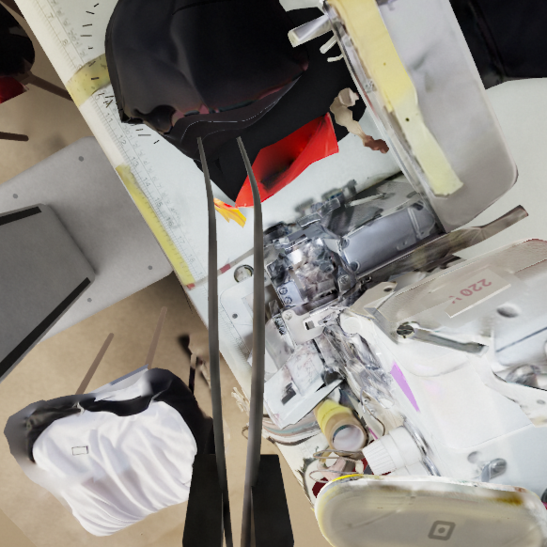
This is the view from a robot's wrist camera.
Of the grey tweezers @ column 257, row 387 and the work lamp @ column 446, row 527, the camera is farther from the work lamp.
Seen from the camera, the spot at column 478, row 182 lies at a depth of 12.7 in.
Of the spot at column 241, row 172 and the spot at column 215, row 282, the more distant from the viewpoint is the spot at column 241, row 172.
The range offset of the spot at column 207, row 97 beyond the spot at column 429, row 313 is 1.4 in.
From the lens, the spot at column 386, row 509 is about 4.8 in away.
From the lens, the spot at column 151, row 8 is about 9.2 in away.
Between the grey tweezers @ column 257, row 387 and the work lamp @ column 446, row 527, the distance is 4.0 in.
